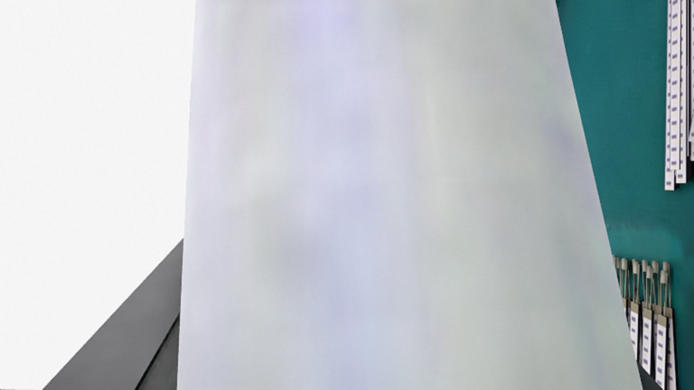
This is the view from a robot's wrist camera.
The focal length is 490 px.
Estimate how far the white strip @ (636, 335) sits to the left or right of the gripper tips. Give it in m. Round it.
0.23 to the right
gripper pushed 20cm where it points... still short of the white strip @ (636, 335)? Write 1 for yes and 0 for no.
1
